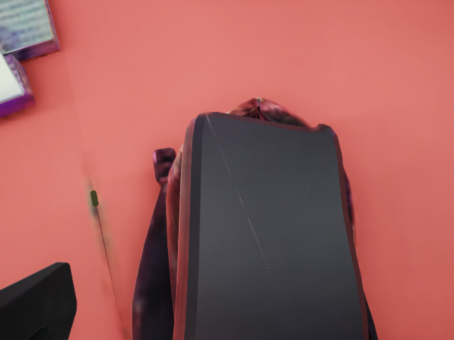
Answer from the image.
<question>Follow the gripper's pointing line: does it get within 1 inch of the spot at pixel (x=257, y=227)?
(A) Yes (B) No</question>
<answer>(A) Yes</answer>
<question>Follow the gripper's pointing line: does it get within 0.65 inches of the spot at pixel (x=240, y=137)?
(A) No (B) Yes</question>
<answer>(A) No</answer>
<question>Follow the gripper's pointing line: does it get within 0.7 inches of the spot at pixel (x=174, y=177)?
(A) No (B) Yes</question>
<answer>(A) No</answer>
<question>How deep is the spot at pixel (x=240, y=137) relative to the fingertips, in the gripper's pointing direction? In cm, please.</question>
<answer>2.1 centimetres</answer>
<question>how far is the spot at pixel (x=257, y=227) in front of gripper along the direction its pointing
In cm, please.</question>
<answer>0.6 centimetres</answer>
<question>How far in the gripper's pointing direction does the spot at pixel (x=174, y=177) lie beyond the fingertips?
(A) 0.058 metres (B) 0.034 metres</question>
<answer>(B) 0.034 metres</answer>
